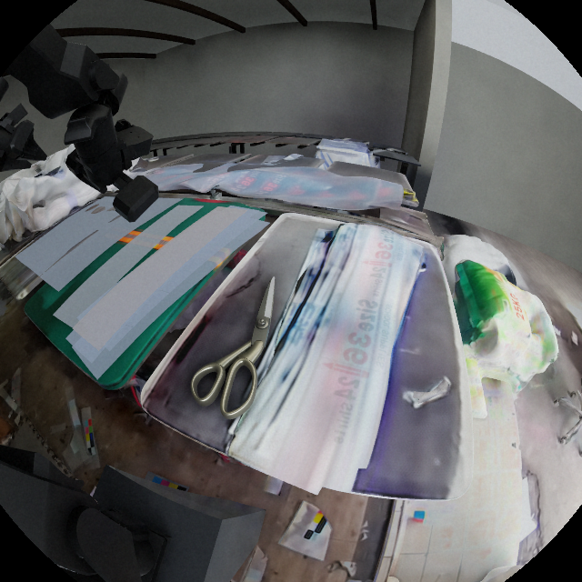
- I want to know how far the large translucent sheet at (34, 260) is from the camera.
- about 0.456 m
- Tell which is farther away: the thin flat sheet at (140, 242) or the white-rimmed tray at (442, 454).
- the thin flat sheet
- For this image, determine the depth of the spot at pixel (176, 411).
- about 0.234 m
